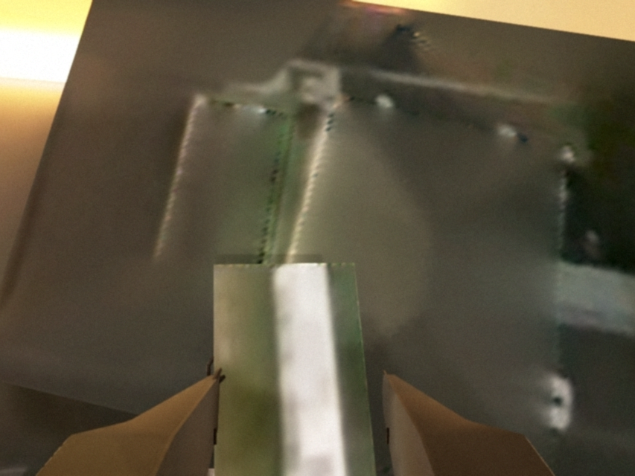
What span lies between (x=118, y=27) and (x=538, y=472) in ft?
0.540

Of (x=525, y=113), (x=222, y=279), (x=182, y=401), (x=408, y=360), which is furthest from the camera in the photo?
(x=525, y=113)

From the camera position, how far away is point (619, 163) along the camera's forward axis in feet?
0.470

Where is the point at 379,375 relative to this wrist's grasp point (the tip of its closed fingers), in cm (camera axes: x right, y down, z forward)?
(1.9, 0.6, 3.2)

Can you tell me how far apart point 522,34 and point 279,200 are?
0.304 feet

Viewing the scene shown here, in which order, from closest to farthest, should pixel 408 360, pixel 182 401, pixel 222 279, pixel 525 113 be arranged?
pixel 182 401, pixel 222 279, pixel 408 360, pixel 525 113

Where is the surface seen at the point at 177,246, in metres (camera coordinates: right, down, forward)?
(-0.038, 0.002, 0.136)

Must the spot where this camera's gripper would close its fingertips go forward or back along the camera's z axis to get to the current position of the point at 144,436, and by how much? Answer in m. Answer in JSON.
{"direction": "back", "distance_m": 0.036}

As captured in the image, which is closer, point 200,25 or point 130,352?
point 130,352

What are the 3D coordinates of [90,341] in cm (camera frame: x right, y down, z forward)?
(-5.9, 2.7, 12.8)

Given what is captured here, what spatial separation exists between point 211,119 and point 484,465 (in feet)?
0.401

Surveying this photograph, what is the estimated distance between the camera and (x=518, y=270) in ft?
0.439

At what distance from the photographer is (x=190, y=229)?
0.138m

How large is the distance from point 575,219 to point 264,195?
3.36 inches

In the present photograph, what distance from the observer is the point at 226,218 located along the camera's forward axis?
0.139 m

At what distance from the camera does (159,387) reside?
0.125m

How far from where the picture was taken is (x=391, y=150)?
0.475 ft

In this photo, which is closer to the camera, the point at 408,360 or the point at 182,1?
the point at 408,360

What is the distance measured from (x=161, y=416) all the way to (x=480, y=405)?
0.085 m

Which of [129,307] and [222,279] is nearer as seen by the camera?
[222,279]

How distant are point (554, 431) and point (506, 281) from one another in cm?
3.7

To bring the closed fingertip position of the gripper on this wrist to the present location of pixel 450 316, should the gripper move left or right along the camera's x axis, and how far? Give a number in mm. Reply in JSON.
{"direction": "right", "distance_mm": 38}

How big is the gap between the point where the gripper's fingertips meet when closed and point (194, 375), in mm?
42

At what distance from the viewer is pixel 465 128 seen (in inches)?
5.79

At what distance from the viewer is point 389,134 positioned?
0.146m

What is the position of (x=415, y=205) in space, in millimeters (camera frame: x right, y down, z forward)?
(27, -9, 140)

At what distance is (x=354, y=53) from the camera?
0.509 feet
